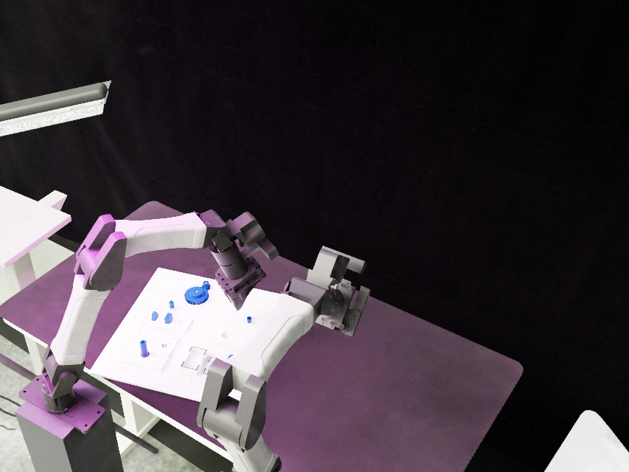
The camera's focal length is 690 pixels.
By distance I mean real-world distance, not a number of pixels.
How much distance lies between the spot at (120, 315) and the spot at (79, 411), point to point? 0.30 m
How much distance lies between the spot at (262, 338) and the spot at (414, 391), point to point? 0.62 m
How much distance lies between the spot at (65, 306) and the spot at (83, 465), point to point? 0.41 m
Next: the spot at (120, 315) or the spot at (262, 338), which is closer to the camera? the spot at (262, 338)
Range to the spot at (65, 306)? 1.75 m
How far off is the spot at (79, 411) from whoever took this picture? 1.50 m
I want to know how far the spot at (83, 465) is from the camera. 1.55 m
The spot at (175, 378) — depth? 1.58 m
